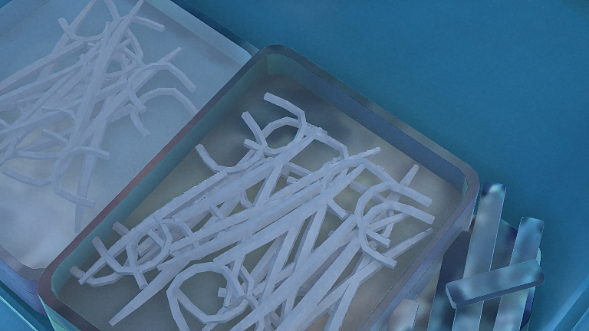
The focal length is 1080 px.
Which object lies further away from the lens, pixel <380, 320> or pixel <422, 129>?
pixel <422, 129>

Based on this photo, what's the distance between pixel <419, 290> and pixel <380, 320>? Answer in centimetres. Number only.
2.5

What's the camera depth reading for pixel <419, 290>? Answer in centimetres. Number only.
29.5

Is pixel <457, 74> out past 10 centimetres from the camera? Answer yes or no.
Yes

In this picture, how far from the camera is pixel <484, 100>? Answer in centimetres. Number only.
29.9

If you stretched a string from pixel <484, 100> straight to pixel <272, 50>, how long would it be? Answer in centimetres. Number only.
6.4

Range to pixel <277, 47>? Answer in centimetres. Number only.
31.8

